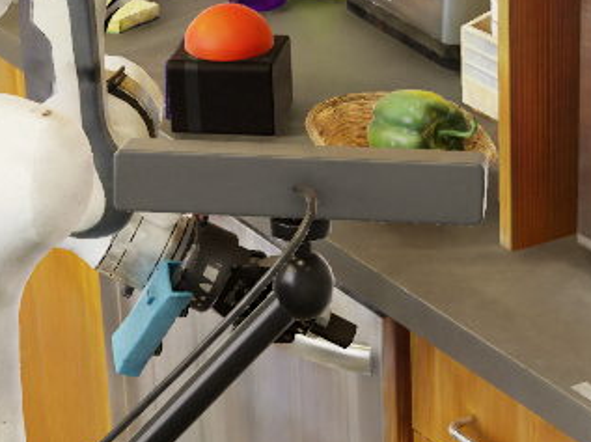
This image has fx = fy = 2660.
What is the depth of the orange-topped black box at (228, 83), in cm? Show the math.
Actual size ~ 12.7 cm
Edges: (227, 133), (231, 3)
Apparent size = sqrt((231 - 227)**2 + (133 - 3)**2) = 130 px
Distance from the camera = focal length * actual size / apparent size = 2660 * 12.7 / 130 = 259.9 cm
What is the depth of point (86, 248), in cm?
225.8
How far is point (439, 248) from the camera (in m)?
2.369
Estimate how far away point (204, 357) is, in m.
2.695
